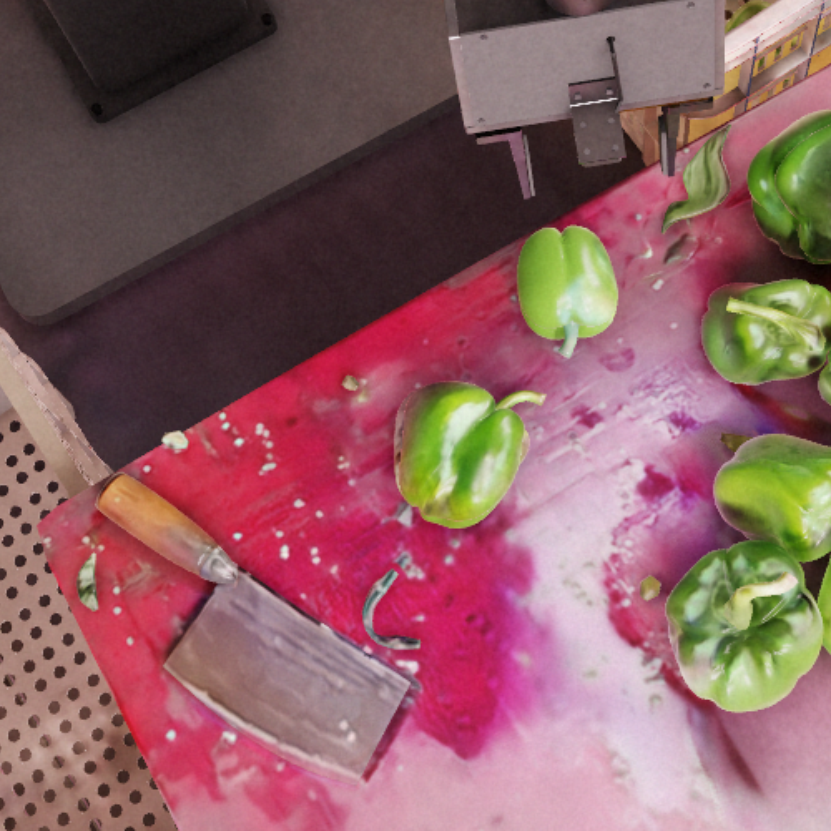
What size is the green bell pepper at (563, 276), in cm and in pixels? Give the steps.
Physical size ≈ 7.5 cm
Edges: (554, 227), (576, 337)
Size in pixels = √((576 − 554)² + (337 − 227)²) = 112 px
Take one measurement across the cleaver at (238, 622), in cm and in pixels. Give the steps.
Physical size ≈ 8.4 cm
Edges: (189, 689), (267, 585)
Size in pixels = √((267 − 189)² + (689 − 585)²) = 130 px
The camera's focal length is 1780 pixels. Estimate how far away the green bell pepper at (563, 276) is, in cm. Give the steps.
Depth = focal length × physical size / size in pixels = 1780 × 7.5 / 112 = 119.2 cm
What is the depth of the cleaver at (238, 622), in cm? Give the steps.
Depth = focal length × physical size / size in pixels = 1780 × 8.4 / 130 = 115.0 cm
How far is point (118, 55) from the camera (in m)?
1.606
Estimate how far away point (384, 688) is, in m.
1.147
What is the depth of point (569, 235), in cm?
117.6
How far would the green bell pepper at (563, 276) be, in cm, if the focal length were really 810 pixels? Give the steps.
Depth = focal length × physical size / size in pixels = 810 × 7.5 / 112 = 54.2 cm
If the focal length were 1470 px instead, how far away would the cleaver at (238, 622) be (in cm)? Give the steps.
Depth = focal length × physical size / size in pixels = 1470 × 8.4 / 130 = 95.0 cm
